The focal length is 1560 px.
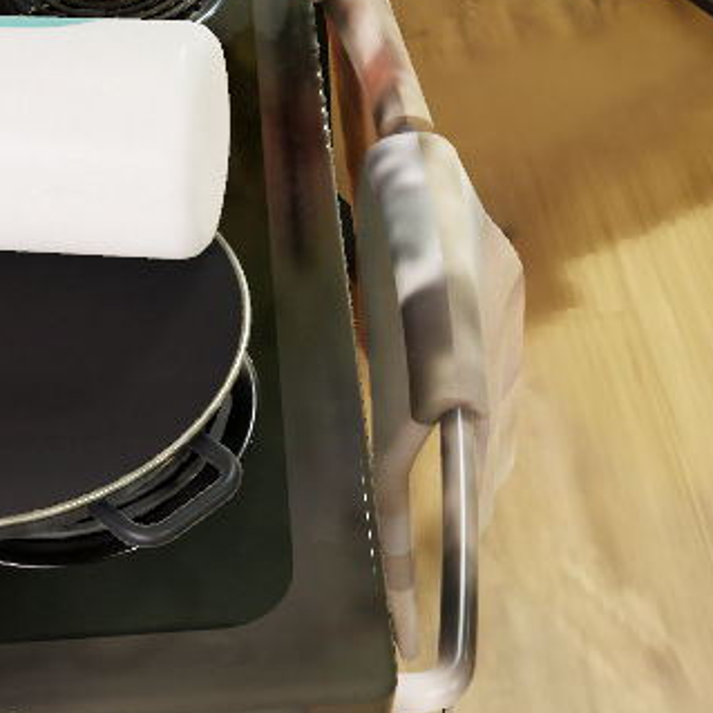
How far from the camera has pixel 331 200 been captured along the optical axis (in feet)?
3.082

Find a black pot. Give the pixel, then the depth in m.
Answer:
[112,521], 0.717 m

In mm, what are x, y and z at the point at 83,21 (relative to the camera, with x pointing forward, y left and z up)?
(783, 140, 172)

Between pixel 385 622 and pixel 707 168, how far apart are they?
5.969 feet

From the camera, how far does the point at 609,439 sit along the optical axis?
2040mm

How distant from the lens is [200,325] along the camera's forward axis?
2.592 feet

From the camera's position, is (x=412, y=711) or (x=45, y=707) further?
(x=412, y=711)

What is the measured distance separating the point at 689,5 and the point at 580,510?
3.808 feet

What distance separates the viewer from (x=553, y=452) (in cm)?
202.6

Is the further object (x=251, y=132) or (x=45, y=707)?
(x=251, y=132)

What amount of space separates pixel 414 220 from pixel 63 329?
30.3cm

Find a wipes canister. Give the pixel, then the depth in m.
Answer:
(141, 146), 0.744 m

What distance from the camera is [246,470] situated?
799 millimetres

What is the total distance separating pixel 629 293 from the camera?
7.313ft

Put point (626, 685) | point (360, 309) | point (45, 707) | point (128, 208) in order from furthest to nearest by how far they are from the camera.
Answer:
1. point (626, 685)
2. point (360, 309)
3. point (128, 208)
4. point (45, 707)

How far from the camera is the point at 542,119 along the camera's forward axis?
2.518 metres

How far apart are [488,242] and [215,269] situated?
1.131ft

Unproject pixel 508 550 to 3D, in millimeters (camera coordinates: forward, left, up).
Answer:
(1918, -182, -233)

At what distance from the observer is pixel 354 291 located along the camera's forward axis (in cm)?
224.2
